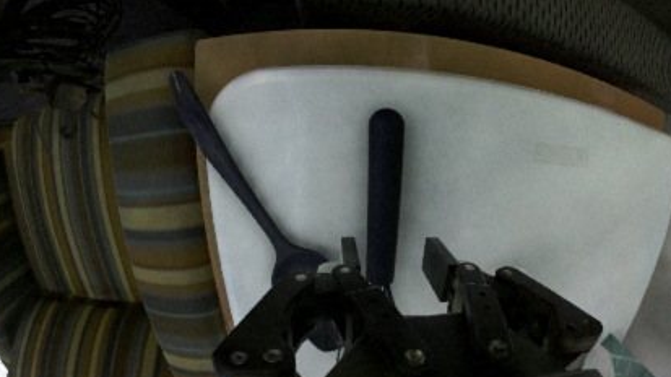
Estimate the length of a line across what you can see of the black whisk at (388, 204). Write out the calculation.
Physical span ≈ 2.2 cm
Edges: (367, 204), (401, 205)
Span in pixels = √((401 - 367)² + (205 - 204)²) = 34 px
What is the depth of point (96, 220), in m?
0.445
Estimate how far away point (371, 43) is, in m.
0.209
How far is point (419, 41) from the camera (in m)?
0.209
